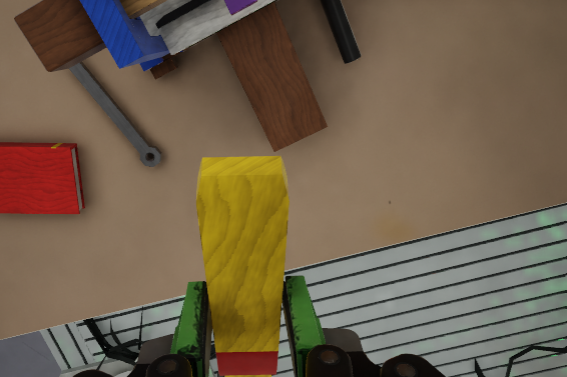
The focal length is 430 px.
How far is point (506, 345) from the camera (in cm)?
69.5
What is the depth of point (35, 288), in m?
0.492
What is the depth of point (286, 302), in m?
0.140
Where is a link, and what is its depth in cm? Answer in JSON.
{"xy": [143, 145], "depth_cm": 42.5}
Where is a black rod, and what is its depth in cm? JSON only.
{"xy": [351, 48], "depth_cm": 36.6}
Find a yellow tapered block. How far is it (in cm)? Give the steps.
Position in the image: (253, 298)
Opposite edges: (206, 278), (283, 278)
Span in the image = 283 − 206 = 77 px
Real span ≈ 2.4 cm
Depth = focal length × real span / span in the image = 430 × 2.4 / 77 = 13.4 cm
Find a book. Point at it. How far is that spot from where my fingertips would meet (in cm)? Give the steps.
Where the fingertips would meet: at (245, 300), depth ≈ 16.0 cm
Book: at (55, 183), depth ≈ 42.8 cm
Ahead = object depth − fingertip depth = 42.8 − 16.0 = 26.8 cm
Right of the fingertips ≈ -18.9 cm
Down from the fingertips ≈ -5.4 cm
Straight-line distance = √(ahead² + right² + down²) = √(26.8² + (-18.9)² + (-5.4)²) = 33.2 cm
